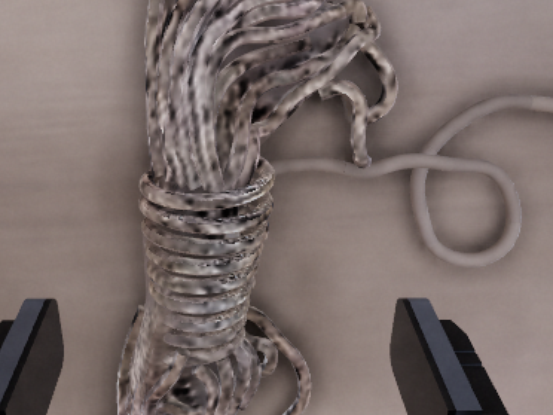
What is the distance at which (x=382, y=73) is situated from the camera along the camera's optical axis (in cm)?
19.4

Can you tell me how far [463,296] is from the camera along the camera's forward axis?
235mm

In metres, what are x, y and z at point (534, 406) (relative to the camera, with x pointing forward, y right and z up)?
(0.253, 0.101, -0.077)

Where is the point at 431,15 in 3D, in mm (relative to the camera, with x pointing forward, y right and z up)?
(200, 51, 64)

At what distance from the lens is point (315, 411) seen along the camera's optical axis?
0.25 metres

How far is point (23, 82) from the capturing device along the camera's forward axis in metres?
0.20

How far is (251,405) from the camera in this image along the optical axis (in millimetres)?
245

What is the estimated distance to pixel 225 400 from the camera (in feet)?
0.72

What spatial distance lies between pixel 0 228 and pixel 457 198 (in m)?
0.17

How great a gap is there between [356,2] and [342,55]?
0.055ft

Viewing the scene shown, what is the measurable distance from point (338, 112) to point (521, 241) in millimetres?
84

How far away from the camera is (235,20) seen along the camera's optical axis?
169 millimetres

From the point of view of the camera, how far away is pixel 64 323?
228 millimetres

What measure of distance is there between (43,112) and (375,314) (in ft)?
0.47

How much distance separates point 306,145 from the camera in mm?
211

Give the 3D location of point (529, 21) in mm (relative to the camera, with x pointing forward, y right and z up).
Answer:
(203, 84, 62)

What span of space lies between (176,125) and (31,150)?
64 mm
